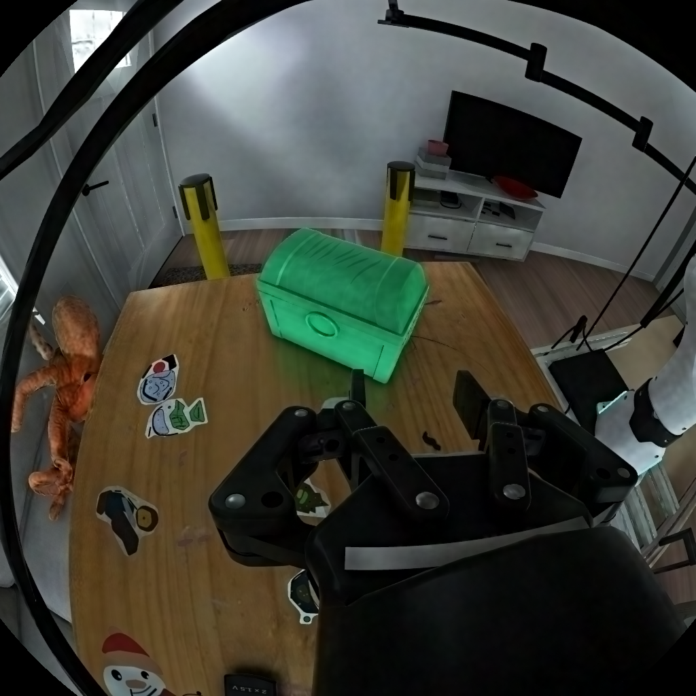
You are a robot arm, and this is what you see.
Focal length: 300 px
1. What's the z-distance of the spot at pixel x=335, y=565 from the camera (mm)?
54
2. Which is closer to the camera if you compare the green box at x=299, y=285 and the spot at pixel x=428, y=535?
spot at pixel x=428, y=535
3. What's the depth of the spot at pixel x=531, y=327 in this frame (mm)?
1705
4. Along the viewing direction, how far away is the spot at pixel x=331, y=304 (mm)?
238
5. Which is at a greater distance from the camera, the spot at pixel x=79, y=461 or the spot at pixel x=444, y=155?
spot at pixel x=444, y=155
